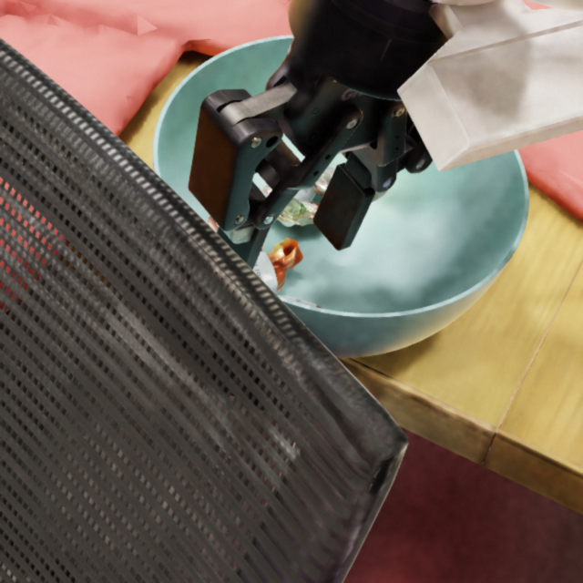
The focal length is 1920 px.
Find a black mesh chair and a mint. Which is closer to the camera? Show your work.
Black mesh chair: at (189, 287), depth ≈ 67.6 cm
Mint: at (289, 212), depth ≈ 89.6 cm
Depths: 67.6 < 89.6
Closer to the camera: black mesh chair
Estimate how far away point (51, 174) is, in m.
0.713
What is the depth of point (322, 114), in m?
0.774
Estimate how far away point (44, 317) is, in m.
0.732
